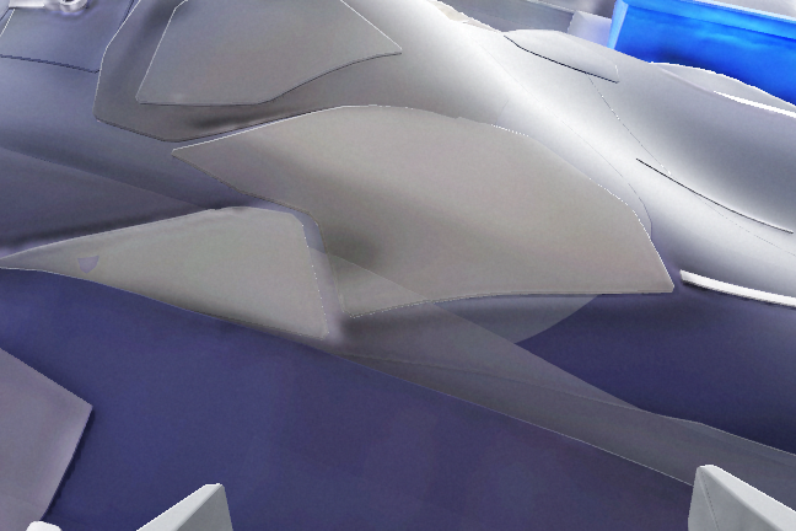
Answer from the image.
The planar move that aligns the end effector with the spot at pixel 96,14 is 0.15 m to the left and 0.08 m up.
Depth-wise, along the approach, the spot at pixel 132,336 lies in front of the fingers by 0.09 m.
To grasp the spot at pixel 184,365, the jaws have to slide left.
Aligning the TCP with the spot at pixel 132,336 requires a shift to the left.
